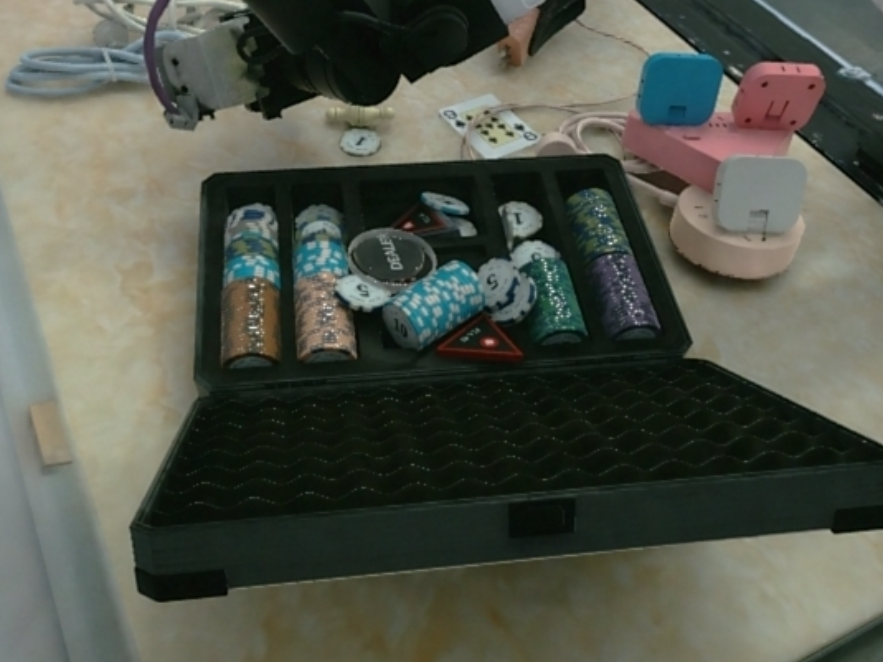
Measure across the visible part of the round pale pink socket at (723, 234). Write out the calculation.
True size ≈ 9.8 cm
Edges: (671, 219), (793, 254)
Size in the image = √((793 - 671)² + (254 - 219)²) = 127 px
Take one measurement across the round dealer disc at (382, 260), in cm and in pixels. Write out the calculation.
True size ≈ 6.2 cm
Edges: (348, 260), (435, 260)
Size in the image = 435 - 348 = 87 px
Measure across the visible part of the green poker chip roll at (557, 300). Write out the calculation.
True size ≈ 3.2 cm
Edges: (531, 307), (575, 296)
Size in the image = √((575 - 531)² + (307 - 296)²) = 45 px
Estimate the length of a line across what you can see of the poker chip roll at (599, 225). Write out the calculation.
True size ≈ 3.7 cm
Edges: (574, 234), (620, 219)
Size in the image = √((620 - 574)² + (234 - 219)²) = 48 px
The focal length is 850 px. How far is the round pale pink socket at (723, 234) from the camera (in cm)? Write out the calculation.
Depth = focal length × true size / size in the image = 850 × 9.8 / 127 = 65.6 cm
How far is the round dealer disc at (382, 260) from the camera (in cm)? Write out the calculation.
Depth = focal length × true size / size in the image = 850 × 6.2 / 87 = 60.6 cm
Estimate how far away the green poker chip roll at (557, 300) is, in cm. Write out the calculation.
Depth = focal length × true size / size in the image = 850 × 3.2 / 45 = 60.4 cm
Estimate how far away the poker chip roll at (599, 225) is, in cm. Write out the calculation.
Depth = focal length × true size / size in the image = 850 × 3.7 / 48 = 65.5 cm
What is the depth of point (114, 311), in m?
0.646
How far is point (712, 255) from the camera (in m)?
0.670
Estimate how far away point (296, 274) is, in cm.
59.2
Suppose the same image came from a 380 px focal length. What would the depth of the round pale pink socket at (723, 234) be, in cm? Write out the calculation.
Depth = focal length × true size / size in the image = 380 × 9.8 / 127 = 29.3 cm
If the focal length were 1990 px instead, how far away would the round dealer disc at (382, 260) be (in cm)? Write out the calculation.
Depth = focal length × true size / size in the image = 1990 × 6.2 / 87 = 141.8 cm
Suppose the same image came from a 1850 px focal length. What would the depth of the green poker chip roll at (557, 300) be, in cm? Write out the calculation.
Depth = focal length × true size / size in the image = 1850 × 3.2 / 45 = 131.6 cm
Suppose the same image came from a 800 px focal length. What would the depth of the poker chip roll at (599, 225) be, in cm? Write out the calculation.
Depth = focal length × true size / size in the image = 800 × 3.7 / 48 = 61.7 cm
